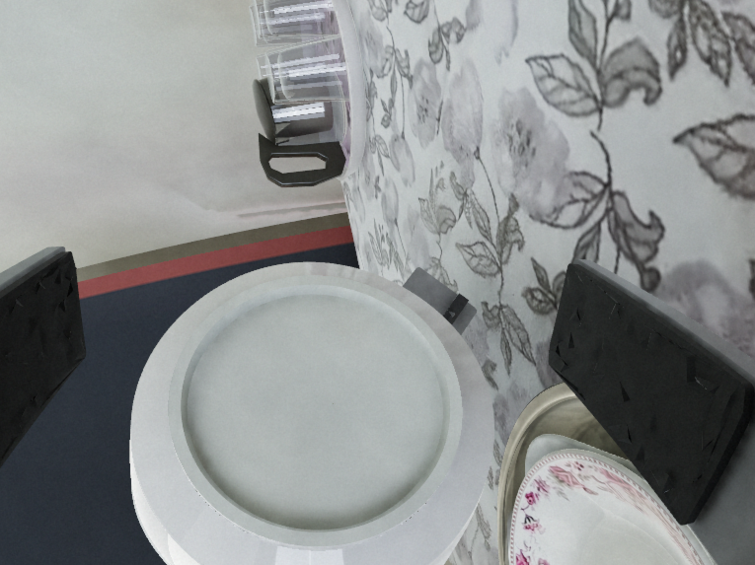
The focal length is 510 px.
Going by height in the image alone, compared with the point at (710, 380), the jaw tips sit higher.
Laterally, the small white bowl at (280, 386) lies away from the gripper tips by 0.4 inches to the left.
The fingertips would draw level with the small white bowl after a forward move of 0.6 inches.
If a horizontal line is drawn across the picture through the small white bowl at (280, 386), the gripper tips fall above it.
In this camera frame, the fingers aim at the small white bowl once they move down.
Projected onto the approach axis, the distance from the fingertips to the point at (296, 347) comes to 0.9 inches.
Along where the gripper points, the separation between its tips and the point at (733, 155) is 1.1 inches.
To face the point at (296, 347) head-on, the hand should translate 0.2 inches to the left and 0.8 inches down.
